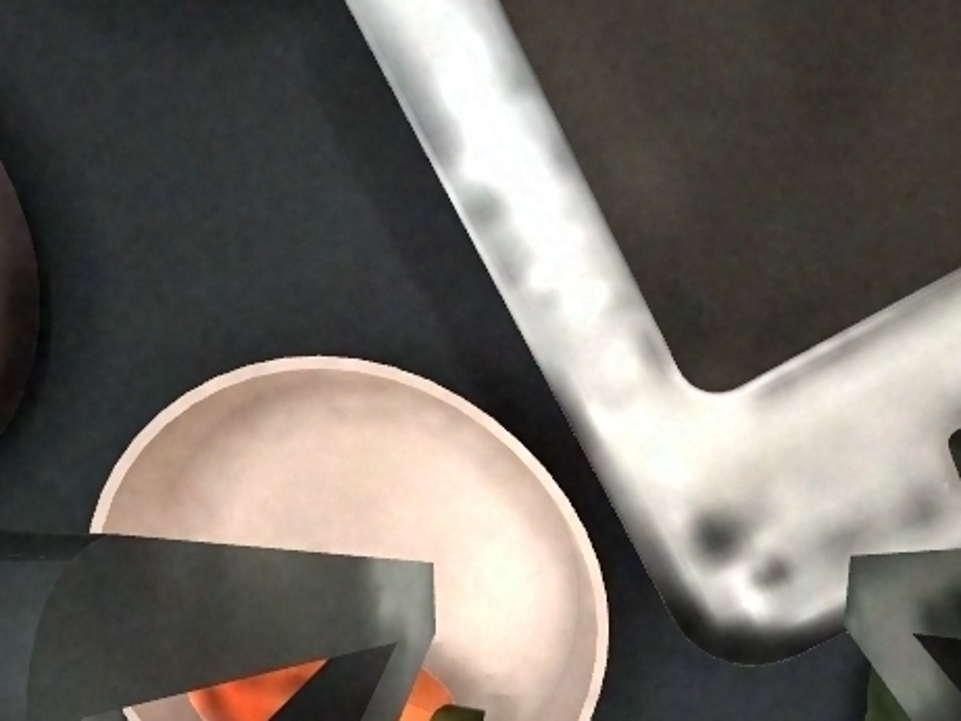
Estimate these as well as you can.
Query: Compare the spot at (x=536, y=234) and the spot at (x=420, y=690): which is nearer the fingertips?
Result: The spot at (x=536, y=234).
Query: Give the depth of the spot at (x=939, y=173) relative to the camera. Report lengths in metres.
Result: 0.154 metres.
Query: In the end effector frame, what up/down move lines me up with the spot at (x=939, y=173) in metres?
Result: 0.056 metres up.
Query: How far across, left or right, is the spot at (x=939, y=173) from the jaws in metres?
Result: 0.060 metres right.
